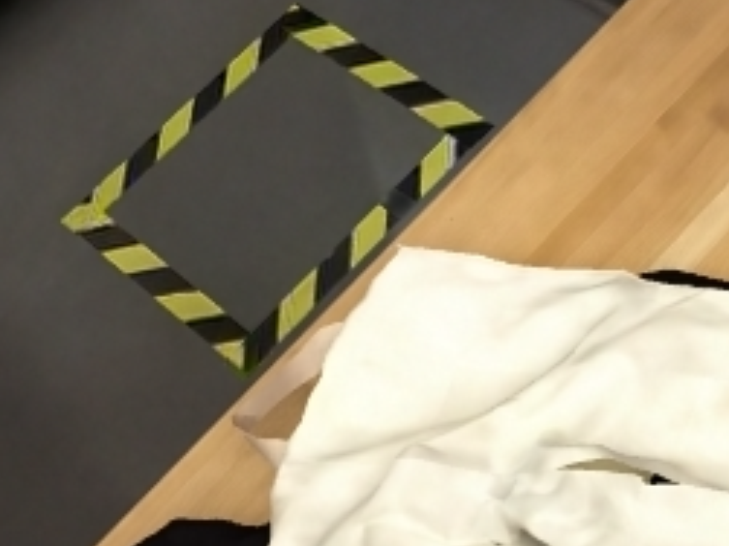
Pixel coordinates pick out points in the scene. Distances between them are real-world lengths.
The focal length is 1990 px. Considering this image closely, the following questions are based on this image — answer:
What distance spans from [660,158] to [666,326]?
19.9 centimetres

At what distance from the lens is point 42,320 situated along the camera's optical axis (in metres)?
2.926

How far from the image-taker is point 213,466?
1.344m

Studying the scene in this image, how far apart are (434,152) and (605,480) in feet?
5.813

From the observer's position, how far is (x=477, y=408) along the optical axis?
1217mm

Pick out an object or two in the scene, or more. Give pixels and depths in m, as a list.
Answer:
- white cloth (428, 405): 1.236 m

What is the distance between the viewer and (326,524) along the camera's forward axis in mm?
1195

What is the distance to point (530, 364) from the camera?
1.219 meters

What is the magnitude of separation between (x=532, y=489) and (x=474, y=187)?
328 mm

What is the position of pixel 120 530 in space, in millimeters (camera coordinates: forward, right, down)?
(1344, -162, 172)

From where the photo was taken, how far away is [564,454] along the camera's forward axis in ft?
3.649

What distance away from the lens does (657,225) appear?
1.314 m

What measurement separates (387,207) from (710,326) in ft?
5.405

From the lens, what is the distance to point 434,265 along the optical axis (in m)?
1.306

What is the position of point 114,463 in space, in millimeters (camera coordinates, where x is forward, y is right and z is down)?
(2723, -337, 257)
